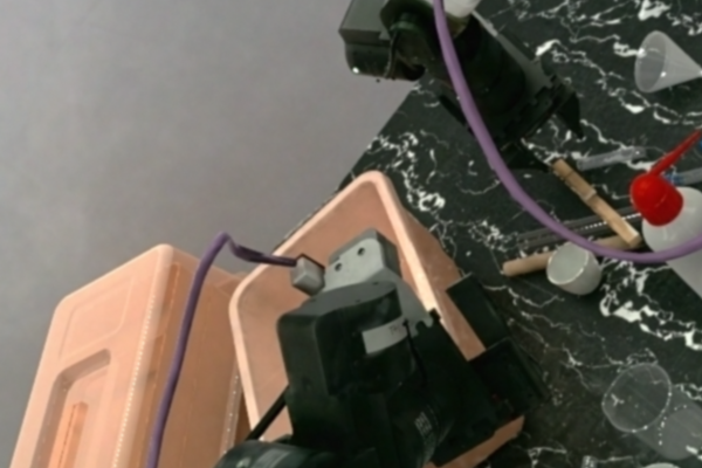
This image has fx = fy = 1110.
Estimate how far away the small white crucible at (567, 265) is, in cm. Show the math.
Actual span ≈ 5.2 cm
Endpoints: (550, 257), (599, 281)
Span in pixels = sqrt((599 - 550)^2 + (281 - 257)^2) = 55 px
Distance from the camera = focal length * actual span / span in pixels = 1110 * 5.2 / 55 = 104.9 cm
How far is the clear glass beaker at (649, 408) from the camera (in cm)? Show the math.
Actual span ≈ 8.6 cm
Endpoints: (617, 376), (694, 453)
Span in pixels = sqrt((694 - 617)^2 + (453 - 376)^2) = 109 px
Distance from the camera = focal length * actual span / span in pixels = 1110 * 8.6 / 109 = 87.6 cm
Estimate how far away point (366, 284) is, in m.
0.66
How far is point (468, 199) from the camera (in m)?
1.21
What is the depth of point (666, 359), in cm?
93.8
